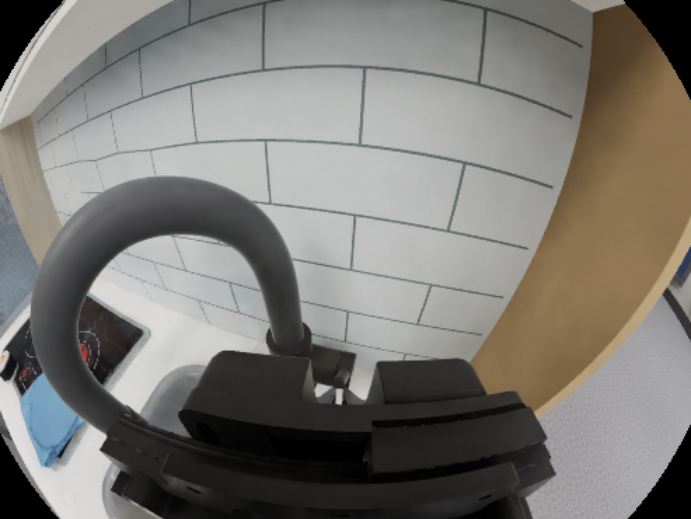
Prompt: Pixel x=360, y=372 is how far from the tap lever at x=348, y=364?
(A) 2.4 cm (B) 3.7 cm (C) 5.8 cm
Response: (C) 5.8 cm

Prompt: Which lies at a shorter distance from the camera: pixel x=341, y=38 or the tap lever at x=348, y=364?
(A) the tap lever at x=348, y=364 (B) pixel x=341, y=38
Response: (B) pixel x=341, y=38

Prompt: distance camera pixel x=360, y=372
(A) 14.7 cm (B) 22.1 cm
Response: (B) 22.1 cm

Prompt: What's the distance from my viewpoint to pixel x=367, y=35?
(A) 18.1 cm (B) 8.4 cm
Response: (B) 8.4 cm

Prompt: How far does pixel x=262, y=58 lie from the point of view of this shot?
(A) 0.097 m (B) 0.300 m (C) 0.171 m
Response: (A) 0.097 m

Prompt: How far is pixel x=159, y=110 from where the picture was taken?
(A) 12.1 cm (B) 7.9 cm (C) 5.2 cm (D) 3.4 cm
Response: (A) 12.1 cm

